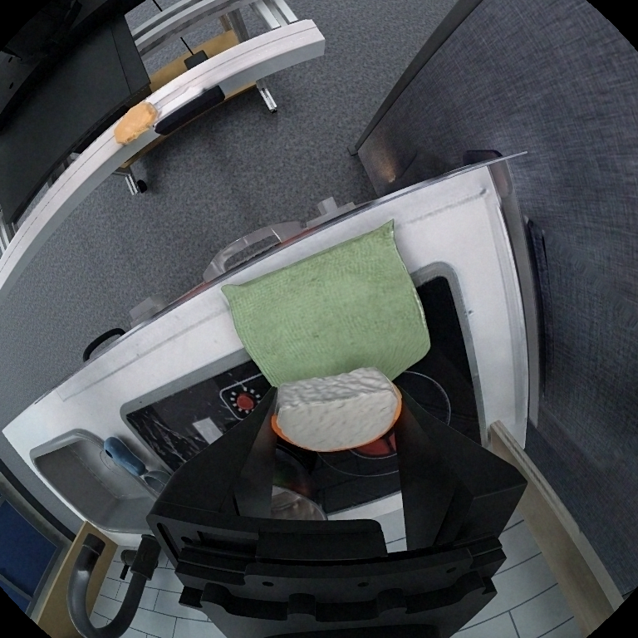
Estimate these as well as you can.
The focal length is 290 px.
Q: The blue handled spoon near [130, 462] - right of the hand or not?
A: no
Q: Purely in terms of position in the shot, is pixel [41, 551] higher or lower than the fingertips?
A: lower
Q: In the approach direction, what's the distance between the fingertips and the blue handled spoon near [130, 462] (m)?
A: 0.043 meters
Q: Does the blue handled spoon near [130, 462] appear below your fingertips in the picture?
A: yes
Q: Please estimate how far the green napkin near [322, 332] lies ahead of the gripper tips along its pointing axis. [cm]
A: 3.1 centimeters
